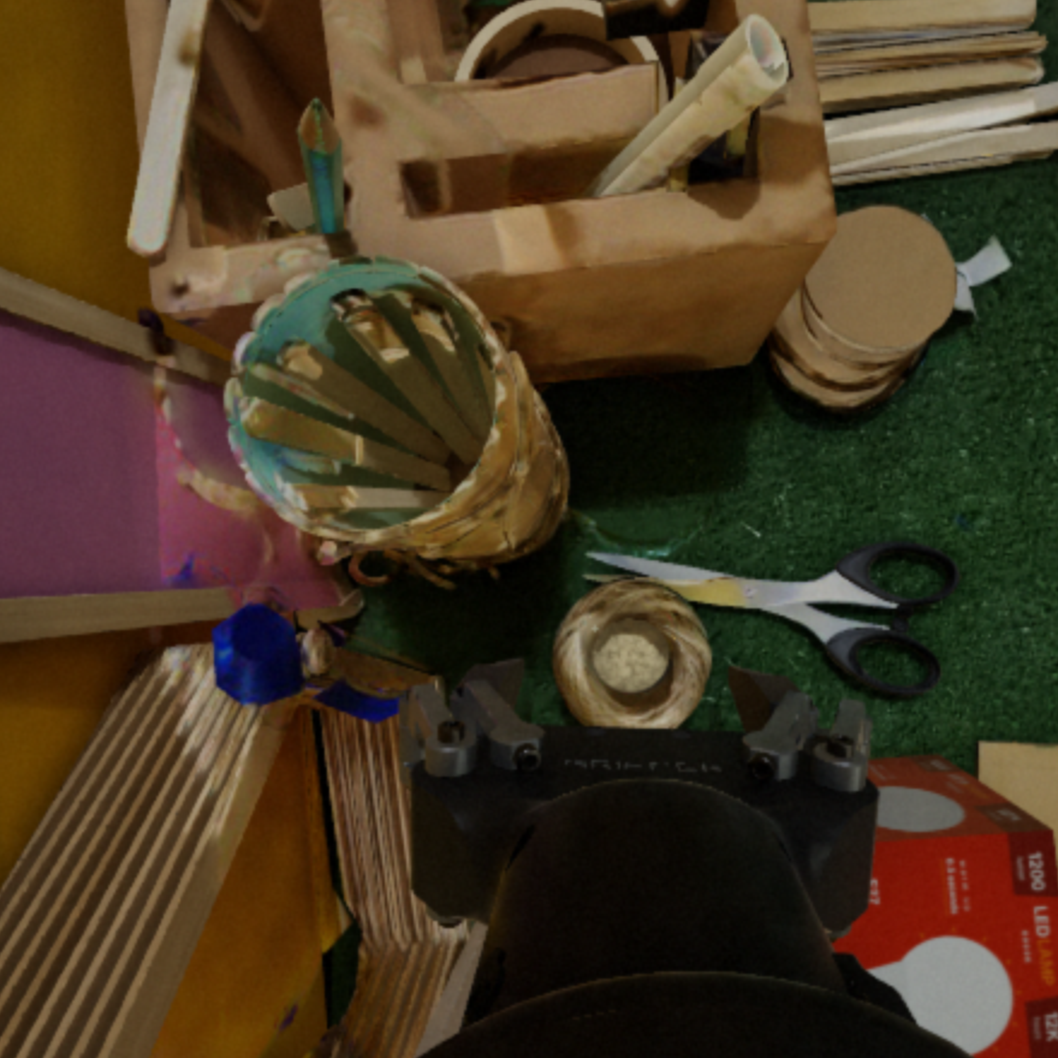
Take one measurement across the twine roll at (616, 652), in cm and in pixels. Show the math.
Real span: about 6.3 cm
Opposite edges: (553, 652), (711, 652)
Span in the image = 711 - 553 = 158 px
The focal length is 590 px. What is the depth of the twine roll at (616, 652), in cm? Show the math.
Distance = focal length * real span / span in the image = 590 * 6.3 / 158 = 23.5 cm
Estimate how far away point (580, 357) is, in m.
0.235
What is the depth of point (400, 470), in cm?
21.5
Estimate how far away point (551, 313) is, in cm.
19.1
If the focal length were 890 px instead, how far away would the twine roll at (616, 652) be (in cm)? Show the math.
Distance = focal length * real span / span in the image = 890 * 6.3 / 158 = 35.5 cm
